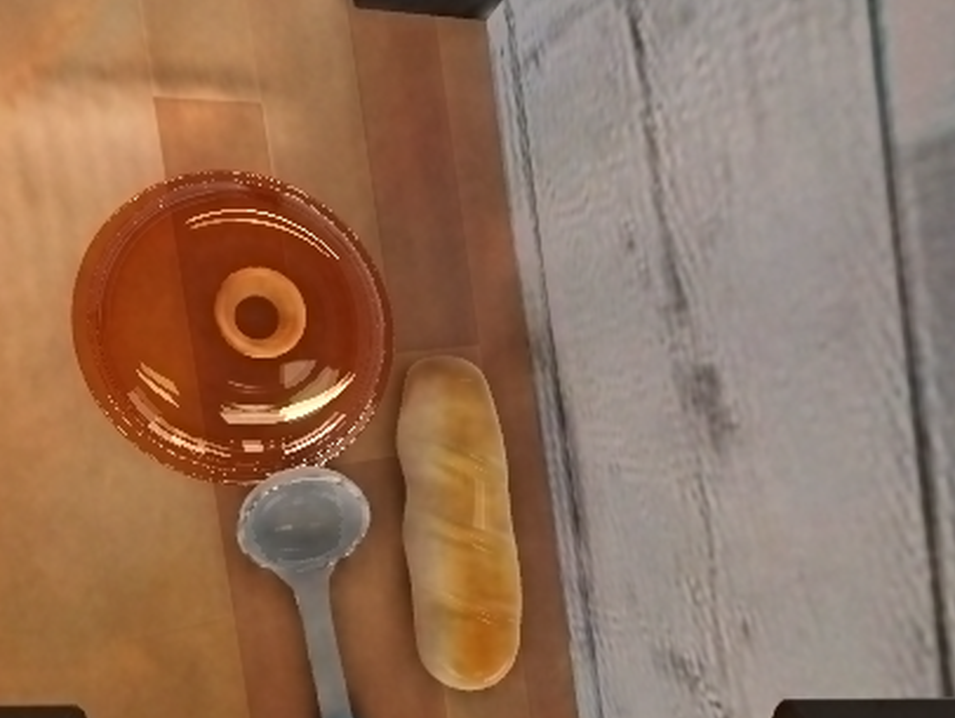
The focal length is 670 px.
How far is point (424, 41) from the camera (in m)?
0.213
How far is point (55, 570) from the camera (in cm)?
17.2
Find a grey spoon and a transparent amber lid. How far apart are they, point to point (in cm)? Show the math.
Grey spoon: at (297, 540), depth ≈ 19.3 cm
Transparent amber lid: at (269, 373), depth ≈ 17.8 cm
Gap in the image plane ≈ 4.6 cm
Depth gap = 19.3 - 17.8 = 1.5 cm
Straight-line distance = √(gap in the image plane² + depth gap²) = √(4.6² + 1.5²) = 4.8 cm
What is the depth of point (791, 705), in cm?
4.7
